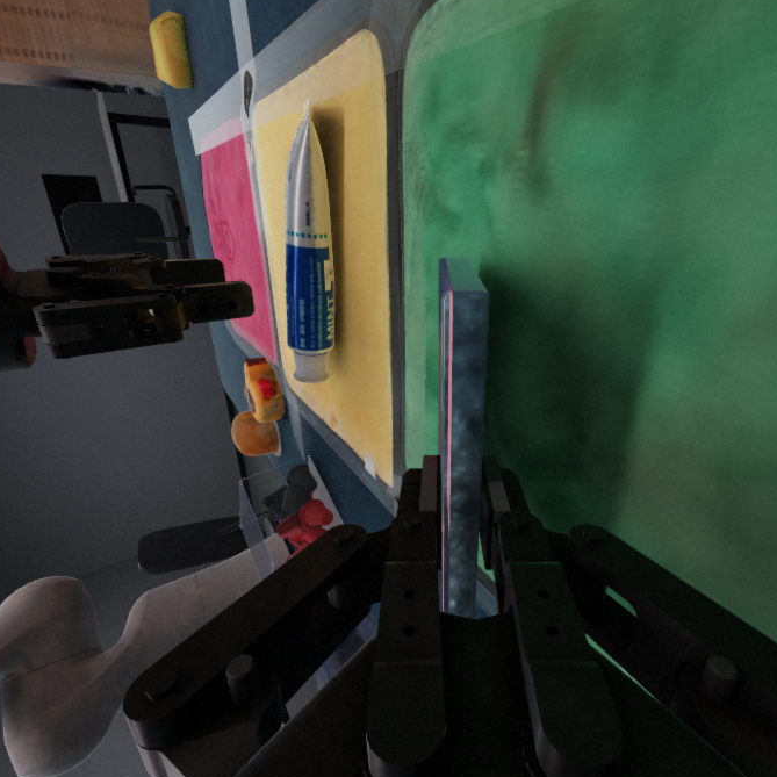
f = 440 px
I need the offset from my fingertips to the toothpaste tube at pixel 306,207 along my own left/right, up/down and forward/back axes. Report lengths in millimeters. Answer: left by 96, up by 99 and forward by 188
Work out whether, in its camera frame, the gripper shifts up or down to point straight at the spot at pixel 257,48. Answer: up
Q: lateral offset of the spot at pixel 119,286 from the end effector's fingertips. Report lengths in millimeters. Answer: left by 184
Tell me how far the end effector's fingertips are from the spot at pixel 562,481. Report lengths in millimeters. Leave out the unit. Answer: 54
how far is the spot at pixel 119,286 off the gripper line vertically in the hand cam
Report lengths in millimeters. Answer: up by 57
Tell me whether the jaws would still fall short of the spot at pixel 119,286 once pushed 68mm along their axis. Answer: yes
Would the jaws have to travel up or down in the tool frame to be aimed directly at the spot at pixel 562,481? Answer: down
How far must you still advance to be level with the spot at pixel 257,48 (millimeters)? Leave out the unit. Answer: 337
